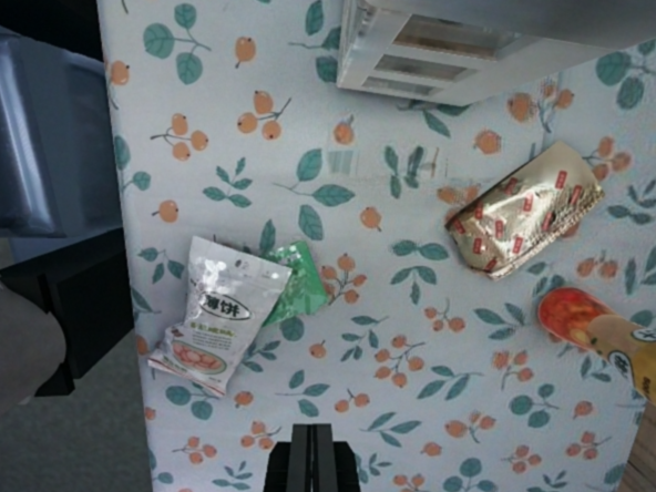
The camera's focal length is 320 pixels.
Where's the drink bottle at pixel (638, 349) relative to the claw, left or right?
right
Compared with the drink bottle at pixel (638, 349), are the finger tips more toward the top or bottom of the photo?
bottom
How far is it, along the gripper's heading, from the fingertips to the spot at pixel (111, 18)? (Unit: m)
0.287 m
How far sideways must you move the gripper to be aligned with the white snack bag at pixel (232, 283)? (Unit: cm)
left: 9.1 cm
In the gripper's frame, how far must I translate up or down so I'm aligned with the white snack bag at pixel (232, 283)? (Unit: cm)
down: 3.0 cm
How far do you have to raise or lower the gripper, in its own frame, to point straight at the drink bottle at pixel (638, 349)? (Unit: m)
down: 0.067 m
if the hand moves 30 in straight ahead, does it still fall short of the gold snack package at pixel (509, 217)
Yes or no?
no
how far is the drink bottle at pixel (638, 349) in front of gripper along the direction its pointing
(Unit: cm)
17.7 cm
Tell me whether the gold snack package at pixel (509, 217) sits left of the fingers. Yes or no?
no
